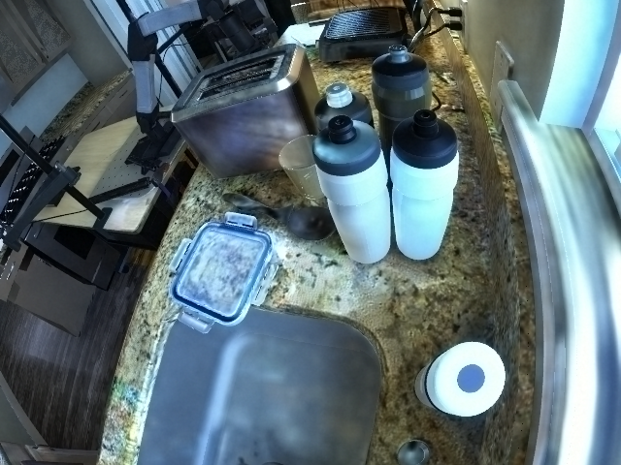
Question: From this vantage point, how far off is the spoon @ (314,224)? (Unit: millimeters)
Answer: 487 millimeters

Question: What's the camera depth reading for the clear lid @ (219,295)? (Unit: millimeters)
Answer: 466 millimeters

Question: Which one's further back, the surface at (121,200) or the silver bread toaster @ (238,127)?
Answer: The surface at (121,200)

